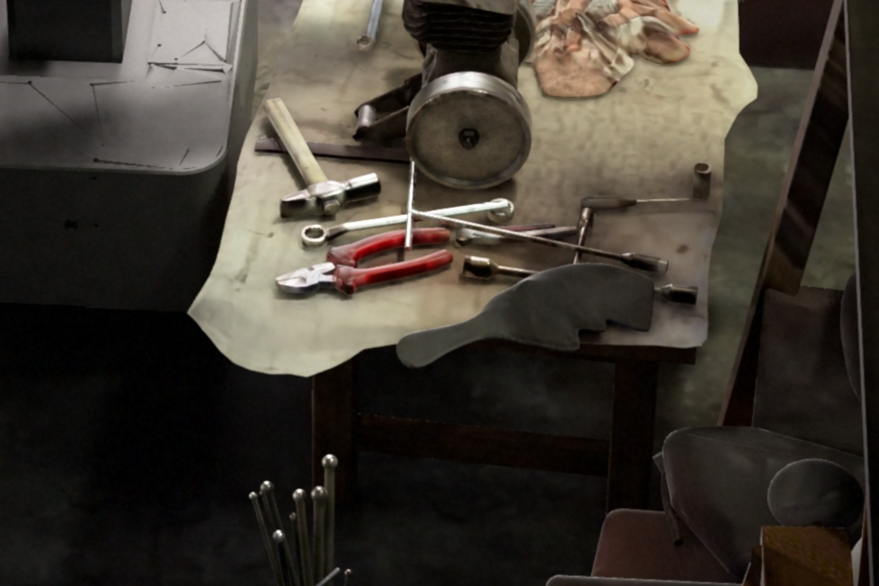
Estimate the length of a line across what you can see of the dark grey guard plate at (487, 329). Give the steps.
Physical size ≈ 26.6 cm
Endpoints: (397, 354), (654, 286)
Size in the image = √((654 - 397)² + (354 - 286)²) = 266 px
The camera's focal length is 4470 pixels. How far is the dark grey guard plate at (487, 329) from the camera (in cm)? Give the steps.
Distance from the camera = focal length · physical size / size in the image = 4470 · 26.6 / 266 = 447.0 cm
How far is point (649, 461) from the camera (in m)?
4.536
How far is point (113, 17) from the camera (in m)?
4.754
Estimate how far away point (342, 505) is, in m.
4.623
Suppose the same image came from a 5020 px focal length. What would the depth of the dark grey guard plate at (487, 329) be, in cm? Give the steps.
Distance from the camera = focal length · physical size / size in the image = 5020 · 26.6 / 266 = 502.0 cm
